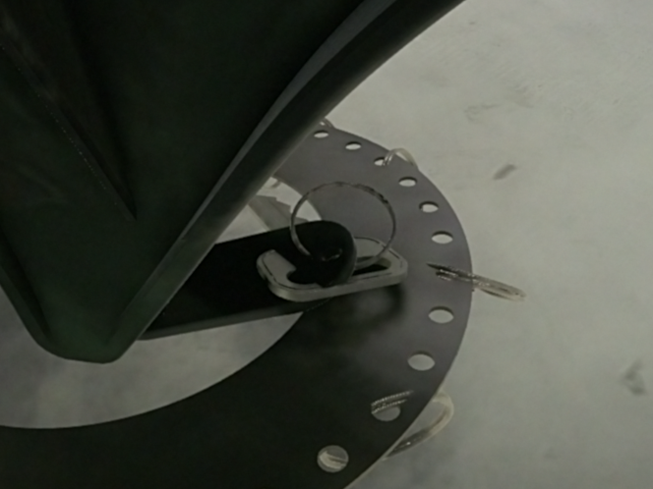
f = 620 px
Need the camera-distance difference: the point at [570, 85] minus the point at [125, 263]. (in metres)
~0.199 metres.
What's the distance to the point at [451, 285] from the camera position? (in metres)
~0.114 metres.
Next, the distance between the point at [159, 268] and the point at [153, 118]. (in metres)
~0.021 metres.
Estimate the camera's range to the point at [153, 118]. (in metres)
~0.071 metres.
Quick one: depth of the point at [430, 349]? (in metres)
~0.101 metres.
